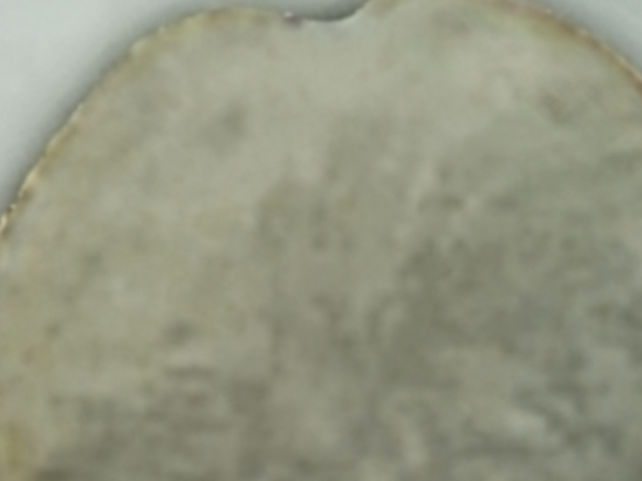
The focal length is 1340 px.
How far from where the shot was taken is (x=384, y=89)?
158 millimetres

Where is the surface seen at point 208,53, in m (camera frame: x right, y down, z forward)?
(-0.013, -0.022, 0.157)

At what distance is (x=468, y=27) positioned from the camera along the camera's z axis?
160mm

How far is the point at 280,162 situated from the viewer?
15.5cm

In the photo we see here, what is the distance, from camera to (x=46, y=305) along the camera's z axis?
5.84 inches

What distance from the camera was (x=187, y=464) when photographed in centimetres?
14.7

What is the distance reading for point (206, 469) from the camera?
0.148 m

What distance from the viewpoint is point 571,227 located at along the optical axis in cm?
15.6

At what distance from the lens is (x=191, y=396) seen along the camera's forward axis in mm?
149

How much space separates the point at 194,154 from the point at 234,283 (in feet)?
0.052

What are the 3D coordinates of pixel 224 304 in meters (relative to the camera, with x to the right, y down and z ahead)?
(-0.011, 0.007, 0.151)

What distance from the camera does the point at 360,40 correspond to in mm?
159

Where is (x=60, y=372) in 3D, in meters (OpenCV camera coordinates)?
(-0.029, 0.015, 0.147)
